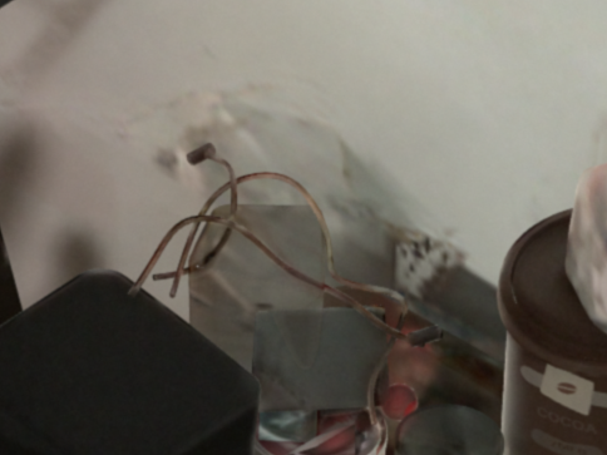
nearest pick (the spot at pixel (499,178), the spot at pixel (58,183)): The spot at pixel (499,178)
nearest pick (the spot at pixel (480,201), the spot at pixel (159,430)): The spot at pixel (159,430)
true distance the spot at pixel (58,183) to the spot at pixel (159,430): 71 cm
